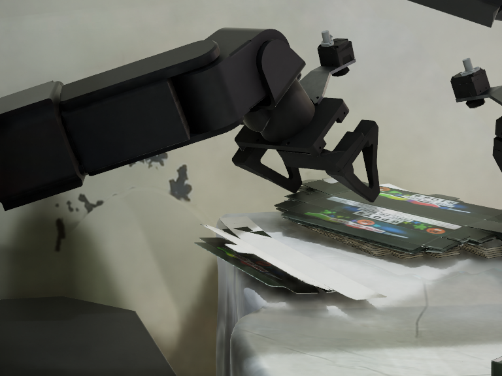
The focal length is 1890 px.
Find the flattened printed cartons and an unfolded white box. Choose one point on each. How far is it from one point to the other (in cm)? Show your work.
Flattened printed cartons: at (410, 217), depth: about 180.0 cm
Unfolded white box: at (282, 266), depth: about 167.1 cm
Offset in the image plane: about 13.1 cm
Depth offset = 180.0 - 167.1 = 12.9 cm
Distance = sqrt(offset in the image plane^2 + depth offset^2) = sqrt(13.1^2 + 12.9^2) = 18.4 cm
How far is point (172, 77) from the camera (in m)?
1.686
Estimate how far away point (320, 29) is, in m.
1.946
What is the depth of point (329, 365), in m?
1.497
